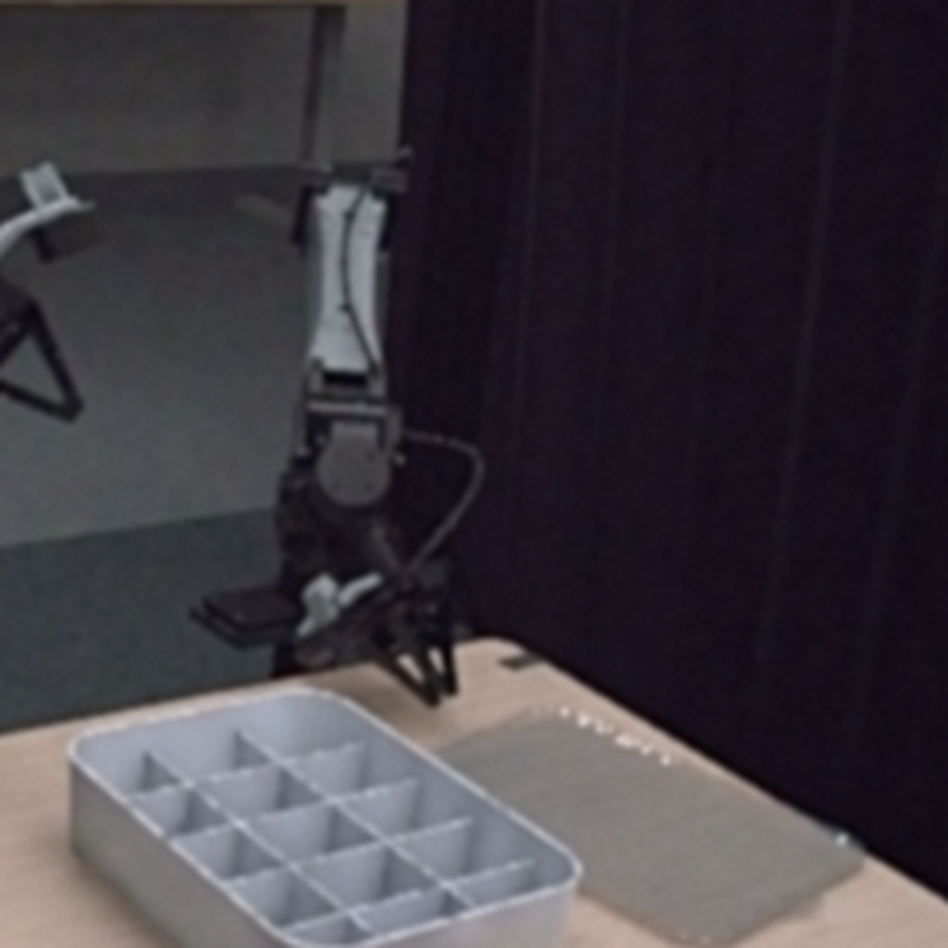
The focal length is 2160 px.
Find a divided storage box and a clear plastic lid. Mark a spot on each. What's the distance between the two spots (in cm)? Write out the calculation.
Divided storage box: at (460, 890), depth: about 140.8 cm
Clear plastic lid: at (729, 855), depth: about 158.2 cm
Difference across the image: about 22.1 cm
Depth difference = 158.2 - 140.8 = 17.4 cm
Distance = sqrt(difference across the image^2 + depth difference^2) = sqrt(22.1^2 + 17.4^2) = 28.1 cm
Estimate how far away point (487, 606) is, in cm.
298.9
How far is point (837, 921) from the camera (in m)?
1.513
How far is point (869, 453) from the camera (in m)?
2.714
